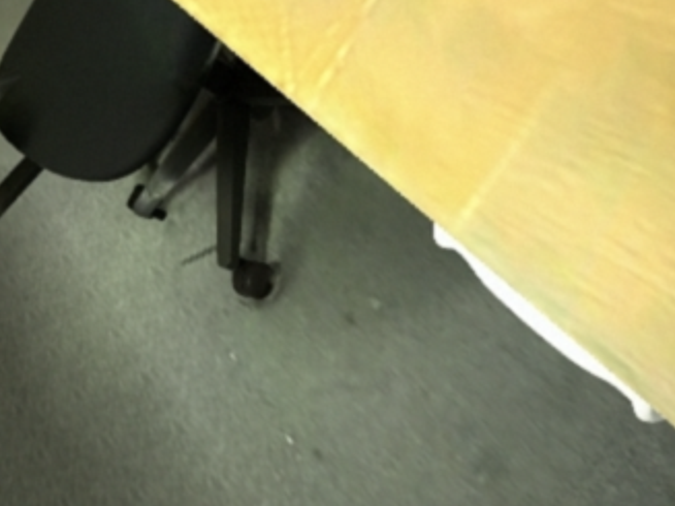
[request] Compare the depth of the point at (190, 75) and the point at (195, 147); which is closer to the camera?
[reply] The point at (190, 75)
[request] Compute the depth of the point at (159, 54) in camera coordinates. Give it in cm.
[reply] About 116.8 centimetres
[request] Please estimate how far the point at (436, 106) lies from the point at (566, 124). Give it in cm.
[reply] About 3.8 centimetres
